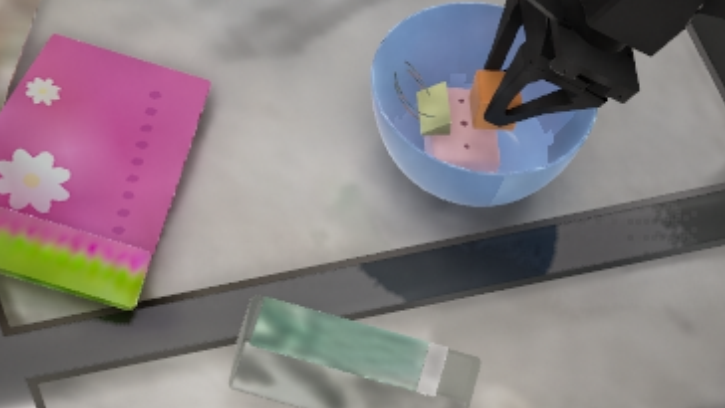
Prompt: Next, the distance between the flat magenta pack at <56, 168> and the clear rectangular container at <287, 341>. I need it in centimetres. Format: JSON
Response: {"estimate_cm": 22}

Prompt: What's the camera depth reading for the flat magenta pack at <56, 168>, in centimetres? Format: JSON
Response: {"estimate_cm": 231}

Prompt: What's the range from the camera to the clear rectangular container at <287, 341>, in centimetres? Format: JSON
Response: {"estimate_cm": 220}

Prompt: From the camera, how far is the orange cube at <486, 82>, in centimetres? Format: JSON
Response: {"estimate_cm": 232}

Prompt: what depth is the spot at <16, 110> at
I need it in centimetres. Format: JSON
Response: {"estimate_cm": 234}

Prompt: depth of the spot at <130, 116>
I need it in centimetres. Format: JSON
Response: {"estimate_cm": 235}

